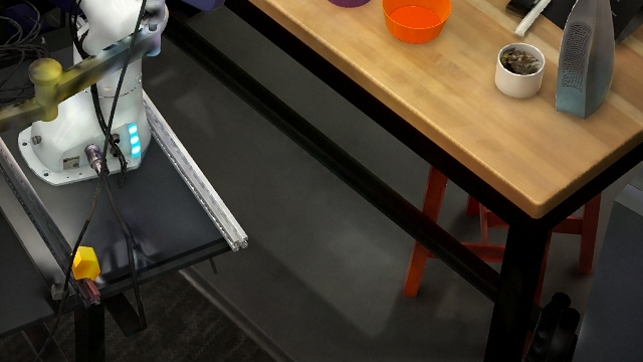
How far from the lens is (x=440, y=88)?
3504 mm

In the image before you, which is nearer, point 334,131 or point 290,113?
point 290,113

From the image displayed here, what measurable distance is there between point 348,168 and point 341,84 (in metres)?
0.643

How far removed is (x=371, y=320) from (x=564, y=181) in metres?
1.105

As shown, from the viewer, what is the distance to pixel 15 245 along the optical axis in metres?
3.348

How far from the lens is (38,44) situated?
12.036 feet

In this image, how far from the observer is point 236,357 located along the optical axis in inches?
169.87

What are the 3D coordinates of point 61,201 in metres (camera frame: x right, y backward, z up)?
(-0.426, -3.403, -0.034)

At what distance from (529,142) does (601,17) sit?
0.782 feet

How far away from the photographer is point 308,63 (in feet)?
12.033

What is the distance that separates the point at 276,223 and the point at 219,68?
0.380m

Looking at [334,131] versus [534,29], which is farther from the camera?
[334,131]

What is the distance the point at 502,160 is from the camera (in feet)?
11.159

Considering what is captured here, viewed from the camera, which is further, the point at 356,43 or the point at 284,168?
the point at 284,168

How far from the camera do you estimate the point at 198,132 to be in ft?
15.508

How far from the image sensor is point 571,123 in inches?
136.52

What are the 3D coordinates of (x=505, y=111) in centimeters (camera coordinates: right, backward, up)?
(30.9, -347.8, 11.7)
